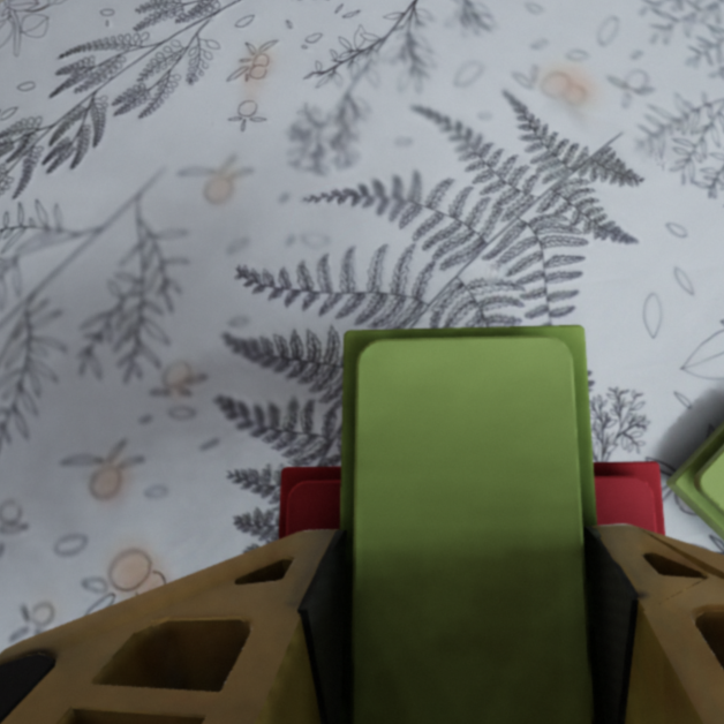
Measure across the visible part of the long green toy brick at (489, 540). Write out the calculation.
Real span ~ 2.8 cm
Edges: (347, 540), (585, 540)
Apparent span = 585 - 347 = 238 px
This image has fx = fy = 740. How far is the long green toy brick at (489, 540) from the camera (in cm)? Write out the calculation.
Depth = focal length * real span / apparent span = 740 * 2.8 / 238 = 8.7 cm
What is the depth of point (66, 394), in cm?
20.9
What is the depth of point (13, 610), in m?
0.196
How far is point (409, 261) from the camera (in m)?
0.215
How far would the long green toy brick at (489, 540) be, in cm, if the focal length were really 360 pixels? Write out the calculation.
Depth = focal length * real span / apparent span = 360 * 2.8 / 238 = 4.2 cm
